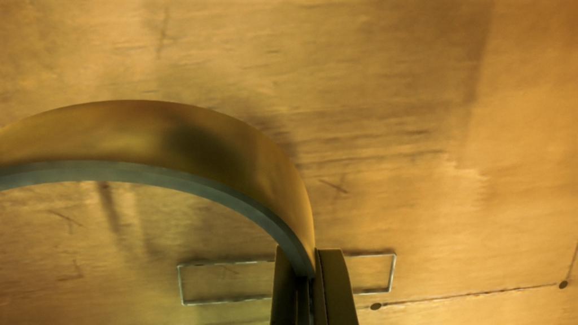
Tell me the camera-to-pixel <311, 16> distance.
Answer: 137mm
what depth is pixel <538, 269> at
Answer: 205mm
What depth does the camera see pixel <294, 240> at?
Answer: 68mm
